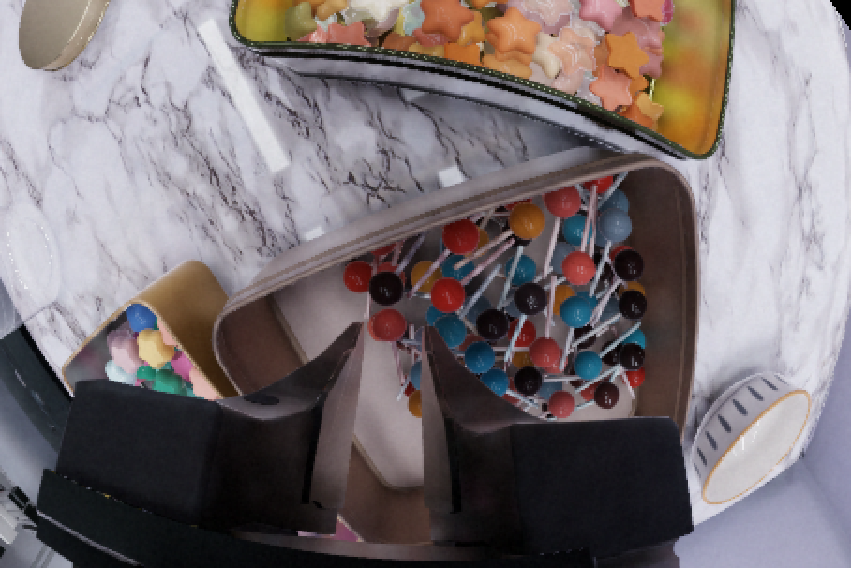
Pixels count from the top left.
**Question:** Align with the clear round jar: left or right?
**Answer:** left

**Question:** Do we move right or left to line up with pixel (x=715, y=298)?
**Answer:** right

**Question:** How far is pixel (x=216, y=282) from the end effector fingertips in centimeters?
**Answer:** approx. 9.9 centimetres

